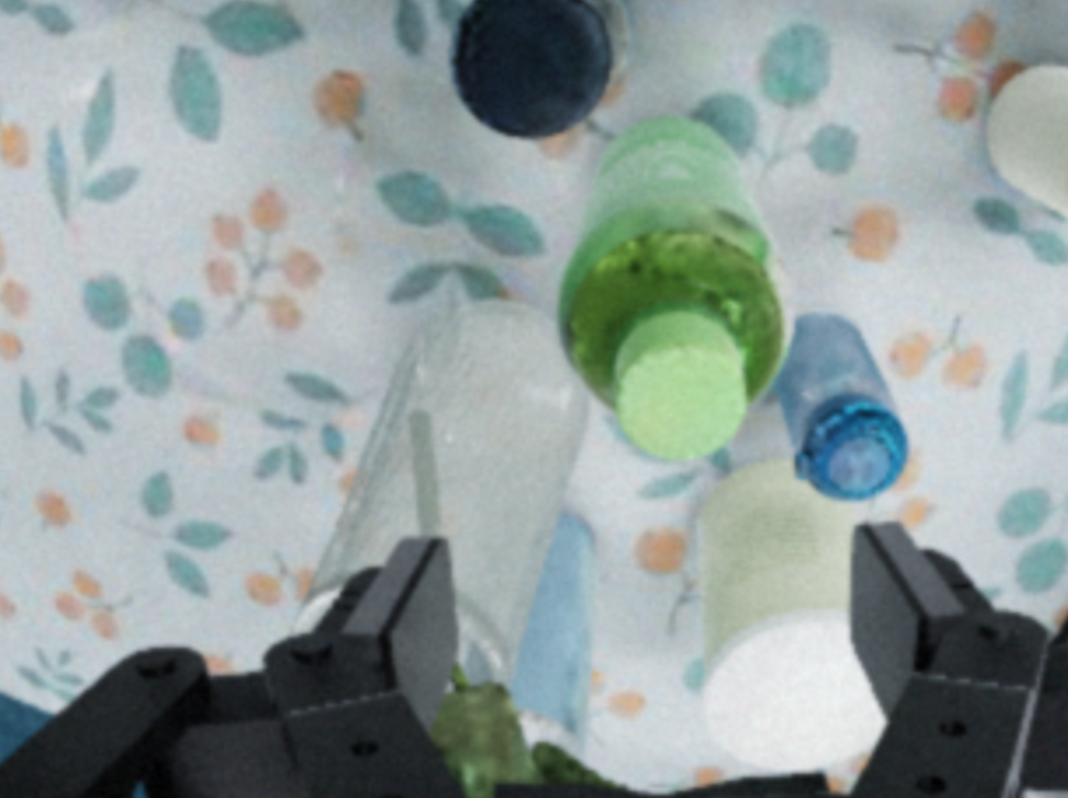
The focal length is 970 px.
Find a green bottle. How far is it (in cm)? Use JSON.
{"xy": [670, 180], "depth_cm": 27.0}
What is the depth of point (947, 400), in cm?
44.0
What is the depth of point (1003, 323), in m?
0.426
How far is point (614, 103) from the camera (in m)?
0.392
